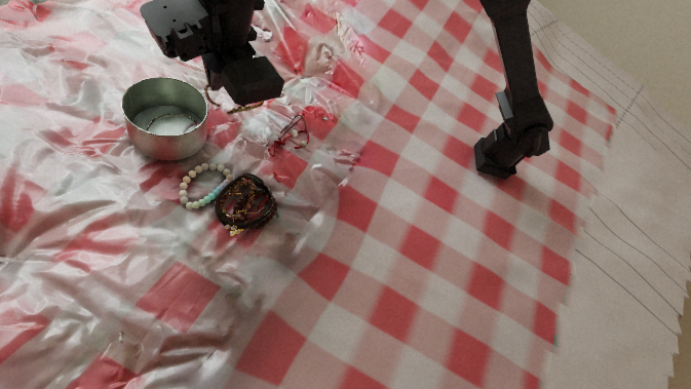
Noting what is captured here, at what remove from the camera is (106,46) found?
591 mm

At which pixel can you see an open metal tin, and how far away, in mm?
[177, 146], 503 mm

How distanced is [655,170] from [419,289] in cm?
73.2

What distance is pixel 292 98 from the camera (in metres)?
0.651

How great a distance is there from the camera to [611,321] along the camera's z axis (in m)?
0.609

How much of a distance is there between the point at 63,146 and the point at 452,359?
21.80 inches

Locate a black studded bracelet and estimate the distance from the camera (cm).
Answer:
(247, 177), 53.7 cm

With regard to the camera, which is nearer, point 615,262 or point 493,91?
point 615,262

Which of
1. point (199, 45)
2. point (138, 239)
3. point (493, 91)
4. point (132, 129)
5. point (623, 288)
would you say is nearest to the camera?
point (199, 45)

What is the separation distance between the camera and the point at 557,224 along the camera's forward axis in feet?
2.253

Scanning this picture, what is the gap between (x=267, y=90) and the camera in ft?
1.458

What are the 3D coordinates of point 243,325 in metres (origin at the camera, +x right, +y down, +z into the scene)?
(-0.114, 0.148, 0.440)

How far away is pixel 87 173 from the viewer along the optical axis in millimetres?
479

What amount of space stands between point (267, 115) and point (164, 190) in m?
0.198

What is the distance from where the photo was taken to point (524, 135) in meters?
0.591

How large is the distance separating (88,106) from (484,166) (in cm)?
60.6

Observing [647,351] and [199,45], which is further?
[647,351]

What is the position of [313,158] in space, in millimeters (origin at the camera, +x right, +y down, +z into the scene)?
(-48, -54, 597)

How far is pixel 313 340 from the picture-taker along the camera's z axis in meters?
0.454
